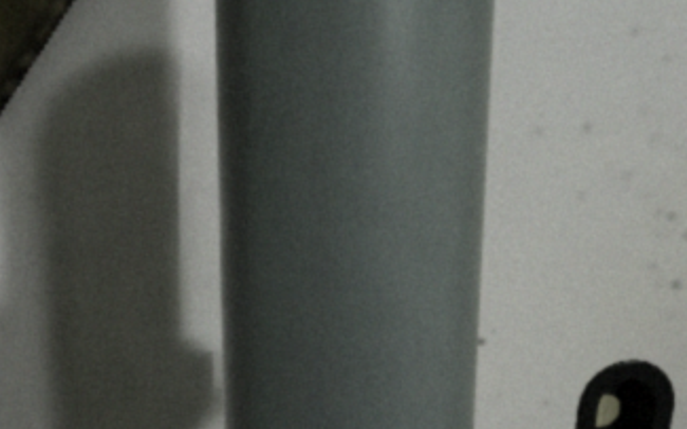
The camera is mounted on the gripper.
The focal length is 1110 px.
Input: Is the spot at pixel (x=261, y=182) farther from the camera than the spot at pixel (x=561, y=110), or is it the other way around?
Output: spot at pixel (x=561, y=110)
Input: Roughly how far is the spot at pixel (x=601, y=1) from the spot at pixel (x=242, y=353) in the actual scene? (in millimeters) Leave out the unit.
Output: 132
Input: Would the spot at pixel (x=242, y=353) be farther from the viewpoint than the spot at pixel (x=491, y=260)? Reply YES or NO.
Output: NO
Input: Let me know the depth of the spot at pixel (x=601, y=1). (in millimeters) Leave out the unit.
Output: 232
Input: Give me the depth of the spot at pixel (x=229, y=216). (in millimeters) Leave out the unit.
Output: 133
